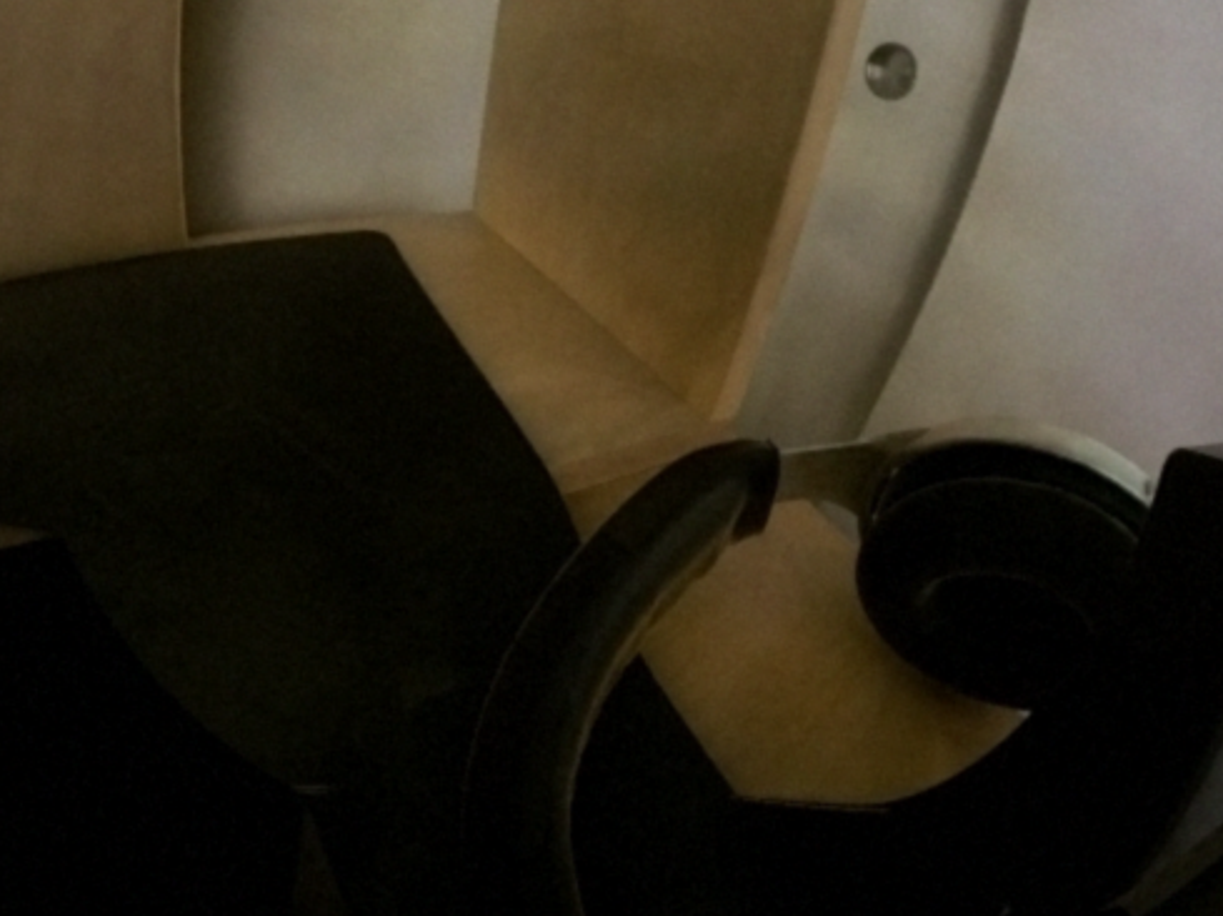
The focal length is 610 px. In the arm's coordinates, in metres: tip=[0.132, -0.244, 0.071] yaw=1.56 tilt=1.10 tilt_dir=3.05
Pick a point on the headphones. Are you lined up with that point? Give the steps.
Headphones: at (969, 521)
Spot straight below the gripper: (528, 838)
Offset right in the image ≈ 0.092 m
Offset up in the image ≈ 0.045 m
Image right, in the arm's axes = (cos(yaw), sin(yaw)) = (cos(1.56), sin(1.56)) = (0.011, 1.000)
Image up, in the arm's axes = (-sin(yaw), cos(yaw)) = (-1.000, 0.011)
Move = offset right × image right + offset up × image up = 0.092 × (0.011, 1.000) + 0.045 × (-1.000, 0.011) = (-0.044, 0.092) m
New position = tip + move = (0.132, -0.244) + (-0.044, 0.092) = (0.088, -0.152) m
Distance to move = √((-0.044)² + 0.092²) = 0.102 m
Lined up (within 0.02 m)? 0.102 ≥ 0.02, so no
